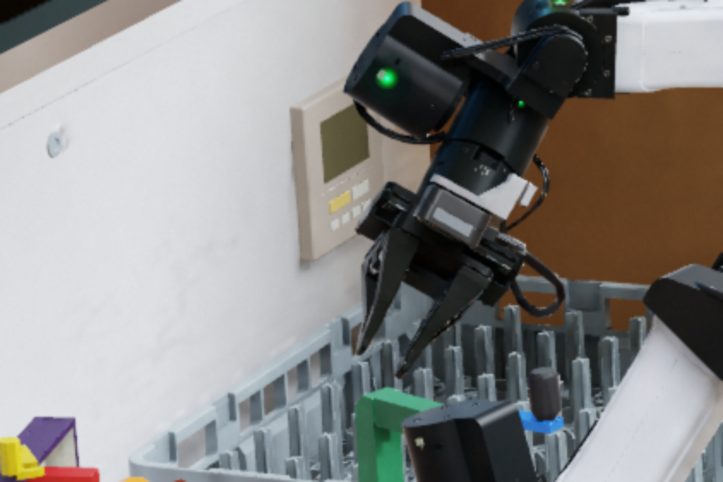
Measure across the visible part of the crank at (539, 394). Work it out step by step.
True size ≈ 4.2 cm
Edge pixels: (537, 369), (542, 431)
Size in the image = √((542 - 537)² + (431 - 369)²) = 62 px
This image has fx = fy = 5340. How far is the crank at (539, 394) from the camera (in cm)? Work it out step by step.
Distance = focal length × true size / size in the image = 5340 × 4.2 / 62 = 361.7 cm
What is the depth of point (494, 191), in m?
3.350
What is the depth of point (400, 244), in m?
3.393
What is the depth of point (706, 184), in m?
4.227
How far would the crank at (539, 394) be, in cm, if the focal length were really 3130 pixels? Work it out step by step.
Distance = focal length × true size / size in the image = 3130 × 4.2 / 62 = 212.0 cm
